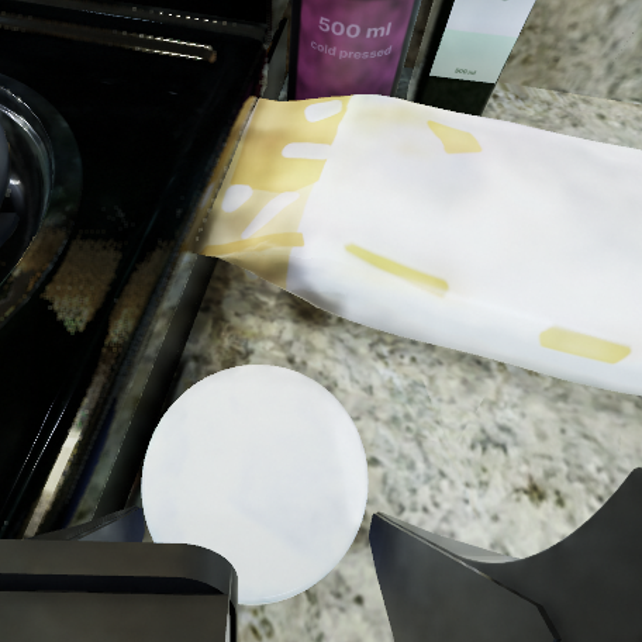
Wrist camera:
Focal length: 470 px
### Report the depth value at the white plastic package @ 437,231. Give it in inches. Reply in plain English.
The camera is separated from the white plastic package @ 437,231 by 8.7 inches.

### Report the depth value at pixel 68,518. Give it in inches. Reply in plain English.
The camera is separated from pixel 68,518 by 5.7 inches.

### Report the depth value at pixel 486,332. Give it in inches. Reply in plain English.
The camera is separated from pixel 486,332 by 8.7 inches.

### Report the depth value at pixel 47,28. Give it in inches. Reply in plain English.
The camera is separated from pixel 47,28 by 10.8 inches.

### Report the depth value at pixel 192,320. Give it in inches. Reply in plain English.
The camera is separated from pixel 192,320 by 9.9 inches.

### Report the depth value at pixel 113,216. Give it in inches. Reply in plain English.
The camera is separated from pixel 113,216 by 8.3 inches.

